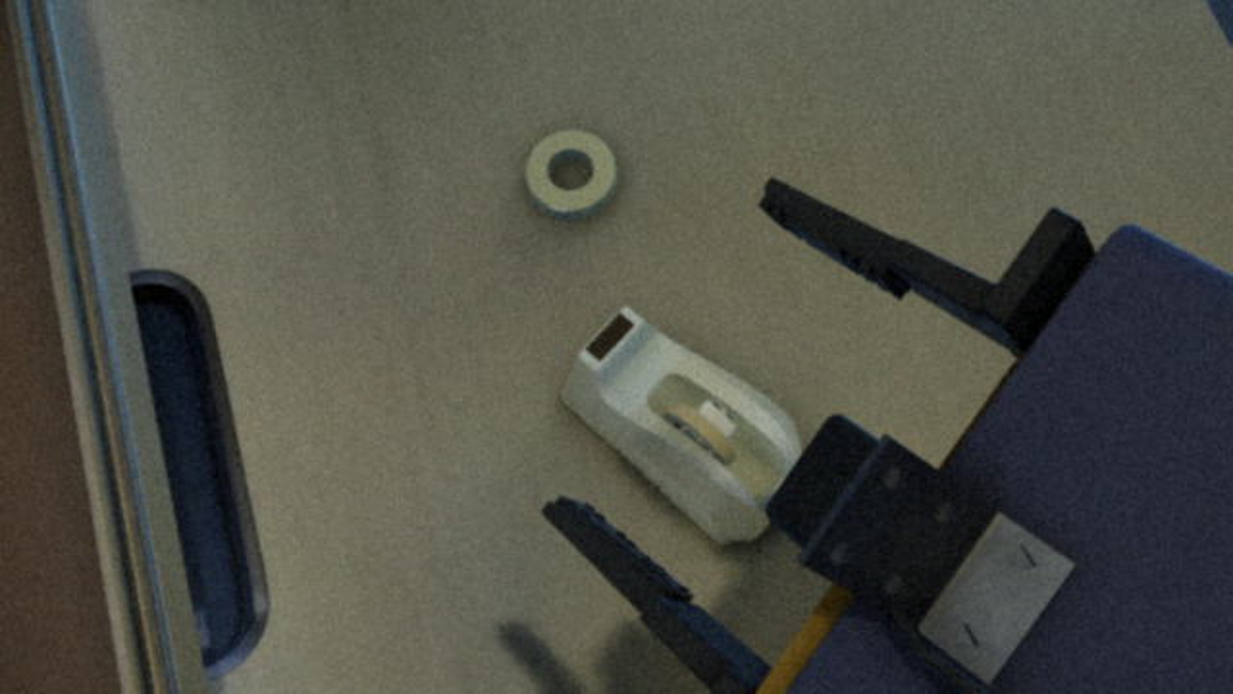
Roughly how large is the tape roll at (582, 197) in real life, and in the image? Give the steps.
Actual span ≈ 4.9 cm
Edge pixels: (571, 131), (571, 221)
Span in pixels = 221 - 131 = 90 px
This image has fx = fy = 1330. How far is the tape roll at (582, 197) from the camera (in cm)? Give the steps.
Depth = focal length × actual span / span in pixels = 1330 × 4.9 / 90 = 72.4 cm
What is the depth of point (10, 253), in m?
0.498
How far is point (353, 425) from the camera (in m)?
0.655
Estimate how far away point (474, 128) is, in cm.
71.1
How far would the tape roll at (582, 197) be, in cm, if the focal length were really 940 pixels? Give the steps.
Depth = focal length × actual span / span in pixels = 940 × 4.9 / 90 = 51.2 cm
